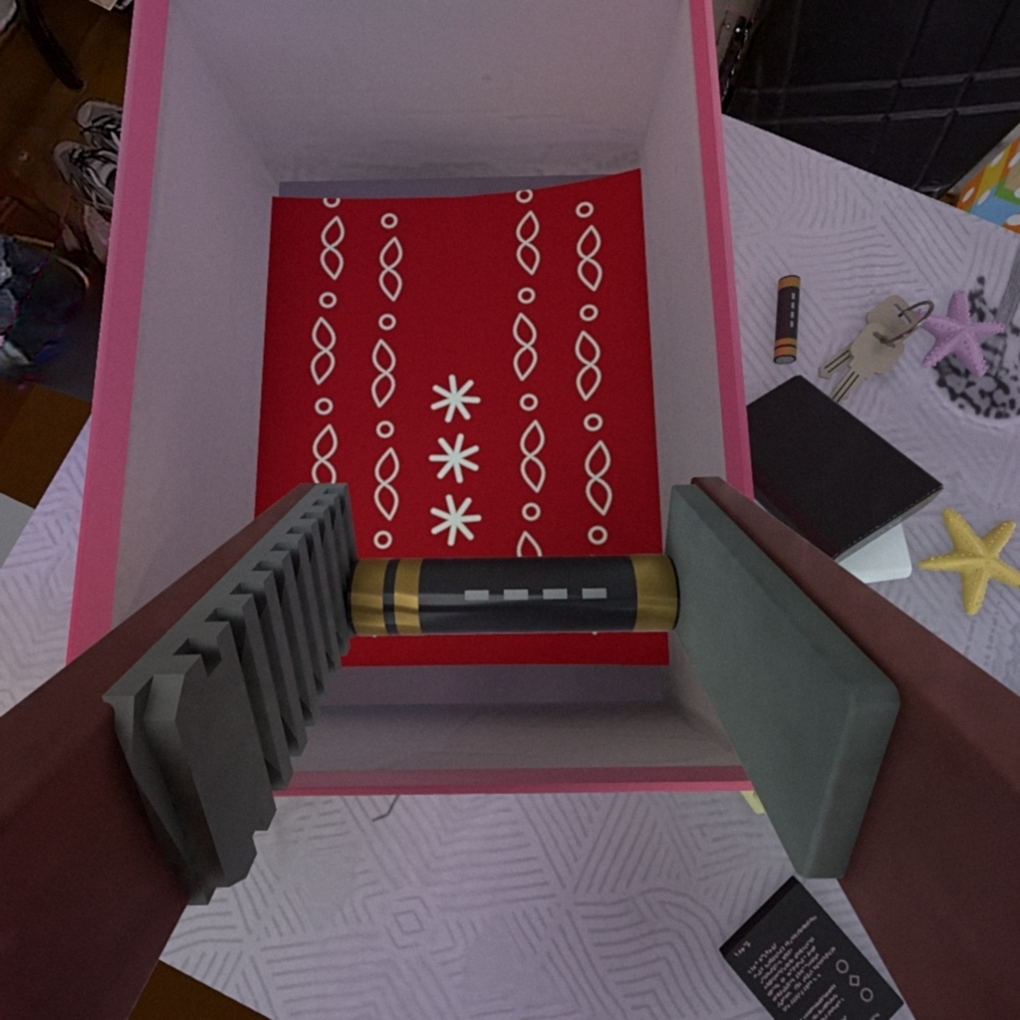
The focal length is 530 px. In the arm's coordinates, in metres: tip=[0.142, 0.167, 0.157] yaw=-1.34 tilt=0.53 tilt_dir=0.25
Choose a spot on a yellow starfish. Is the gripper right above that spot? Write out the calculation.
Yellow starfish: at (975, 551)
Spot straight below the gripper: (514, 576)
Gap right in the image ≈ 0.215 m
Gap up in the image ≈ 0.009 m
Image right, in the arm's axes = (cos(yaw), sin(yaw)) = (cos(-1.34), sin(-1.34)) = (0.229, -0.973)
Image up, in the arm's axes = (-sin(yaw), cos(yaw)) = (0.973, 0.229)
Move = gap right × image right + gap up × image up = 0.215 × (0.229, -0.973) + 0.009 × (0.973, 0.229) = (0.058, -0.207) m
Target = tip + move = (0.142, 0.167) + (0.058, -0.207) = (0.200, -0.040) m
Length of the move = √(0.058² + (-0.207)²) = 0.215 m
Lined up (within 0.02 m)? 0.215 ≥ 0.02, so no
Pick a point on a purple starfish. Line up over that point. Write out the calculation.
Purple starfish: at (950, 328)
Spot straight below the gripper: (514, 576)
Gap right in the image ≈ 0.218 m
Gap up in the image ≈ 0.119 m
Image right, in the arm's axes = (cos(yaw), sin(yaw)) = (cos(-1.34), sin(-1.34)) = (0.229, -0.973)
Image up, in the arm's axes = (-sin(yaw), cos(yaw)) = (0.973, 0.229)
Move = gap right × image right + gap up × image up = 0.218 × (0.229, -0.973) + 0.119 × (0.973, 0.229) = (0.166, -0.185) m
Target = tip + move = (0.142, 0.167) + (0.166, -0.185) = (0.308, -0.018) m
Length of the move = √(0.166² + (-0.185)²) = 0.249 m
Lined up before moving (within 0.02 m)? 0.249 ≥ 0.02, so no
